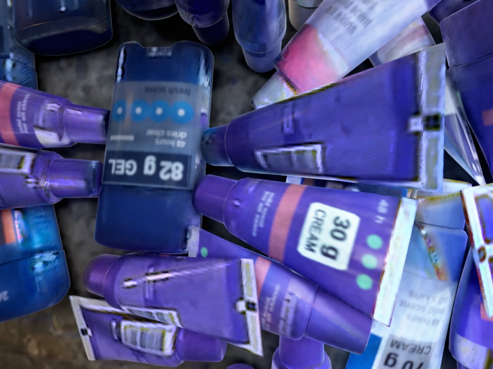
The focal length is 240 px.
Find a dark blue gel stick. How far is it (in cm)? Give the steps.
Position in the image: (142, 155)
Edge pixels: (152, 186), (163, 46)
Size in pixels = √((163 - 152)² + (186 - 46)²) = 140 px
Real size ≈ 7.9 cm
Depth = focal length · real size / size in pixels = 240 · 7.9 / 140 = 13.5 cm
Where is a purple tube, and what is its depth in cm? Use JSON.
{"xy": [230, 287], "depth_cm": 10.6}
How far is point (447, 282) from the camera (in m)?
0.111
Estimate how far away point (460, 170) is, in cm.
13.9
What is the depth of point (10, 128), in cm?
13.3
